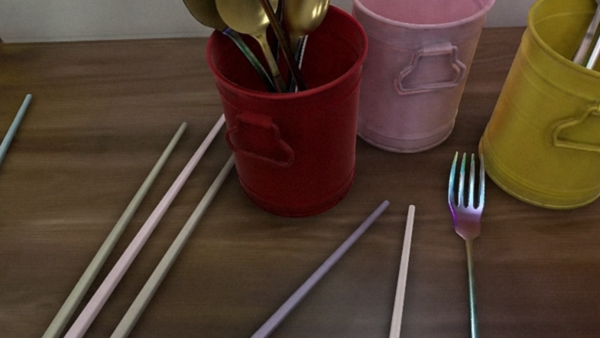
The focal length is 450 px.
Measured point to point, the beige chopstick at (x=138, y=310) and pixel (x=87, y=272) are 4.6cm apart.
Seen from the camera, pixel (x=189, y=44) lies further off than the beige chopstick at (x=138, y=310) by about 17.5cm.
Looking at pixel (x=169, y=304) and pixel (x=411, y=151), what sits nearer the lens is pixel (x=169, y=304).
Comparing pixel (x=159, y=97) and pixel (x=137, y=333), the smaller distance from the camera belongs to pixel (x=137, y=333).
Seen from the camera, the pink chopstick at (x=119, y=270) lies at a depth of 28.2cm.
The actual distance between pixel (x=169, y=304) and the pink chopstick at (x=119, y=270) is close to 4.0cm.
